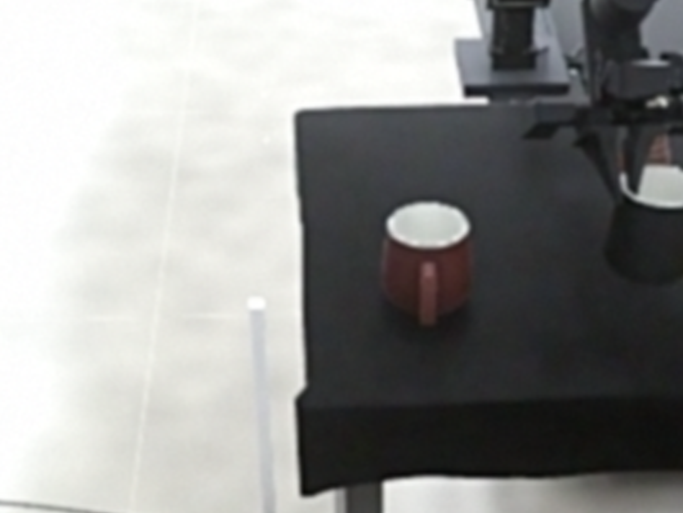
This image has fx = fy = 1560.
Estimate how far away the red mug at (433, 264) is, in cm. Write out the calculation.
Physical size ≈ 8.9 cm
Opposite edges: (382, 264), (471, 264)
Apparent size = 471 − 382 = 89 px
Depth = focal length × physical size ÷ apparent size = 1560 × 8.9 ÷ 89 = 156.0 cm
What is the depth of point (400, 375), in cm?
150.3
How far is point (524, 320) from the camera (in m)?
1.58
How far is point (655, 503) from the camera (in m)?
2.49
